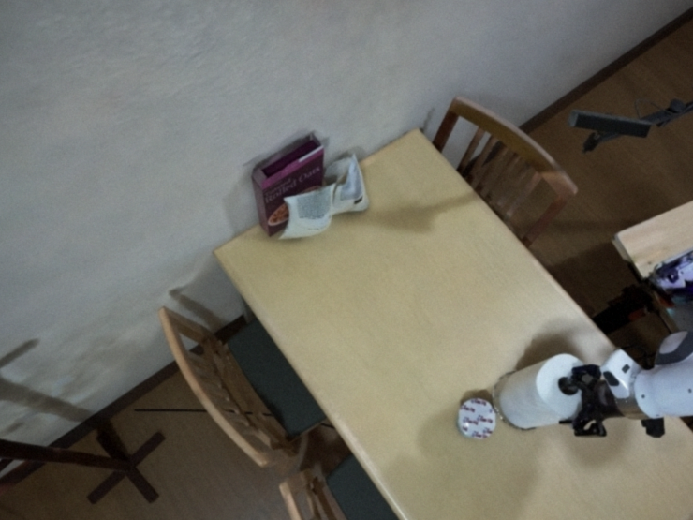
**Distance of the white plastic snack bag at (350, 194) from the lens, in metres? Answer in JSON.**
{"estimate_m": 1.58}

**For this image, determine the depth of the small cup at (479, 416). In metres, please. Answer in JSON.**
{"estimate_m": 1.41}

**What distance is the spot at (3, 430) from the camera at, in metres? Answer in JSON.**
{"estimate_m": 1.65}

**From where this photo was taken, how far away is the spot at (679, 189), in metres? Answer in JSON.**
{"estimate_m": 2.72}

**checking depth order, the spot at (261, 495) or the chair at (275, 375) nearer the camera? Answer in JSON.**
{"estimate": "chair at (275, 375)"}

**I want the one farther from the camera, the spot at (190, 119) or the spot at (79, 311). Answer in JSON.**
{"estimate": "spot at (79, 311)"}

